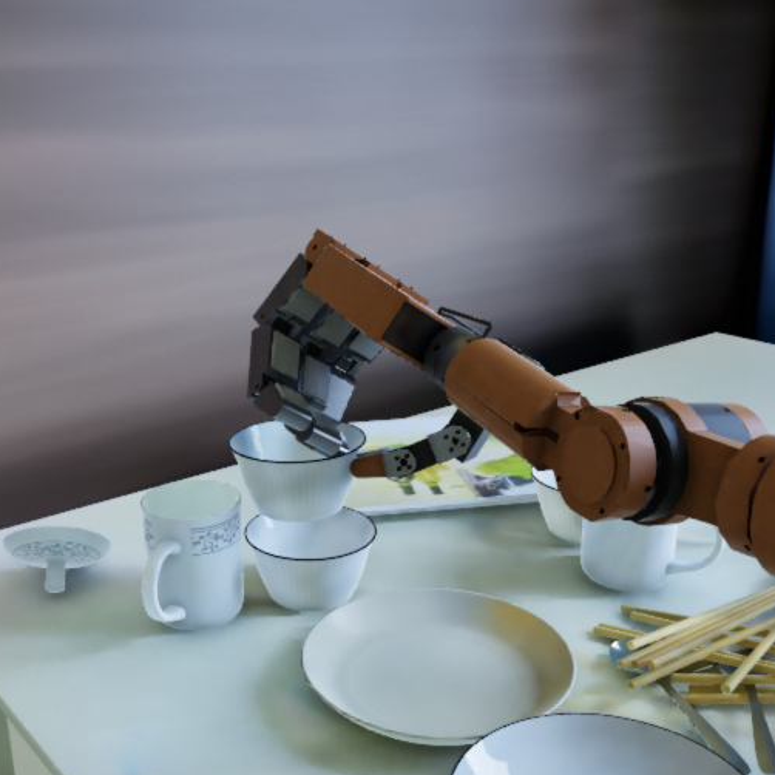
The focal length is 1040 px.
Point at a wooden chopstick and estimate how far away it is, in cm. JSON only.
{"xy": [755, 652], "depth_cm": 74.5}
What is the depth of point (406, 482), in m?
1.12
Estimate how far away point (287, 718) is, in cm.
73.0
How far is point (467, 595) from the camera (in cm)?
83.7
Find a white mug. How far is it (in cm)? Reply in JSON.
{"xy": [187, 538], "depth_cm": 81.2}
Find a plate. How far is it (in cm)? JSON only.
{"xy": [480, 669], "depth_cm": 77.6}
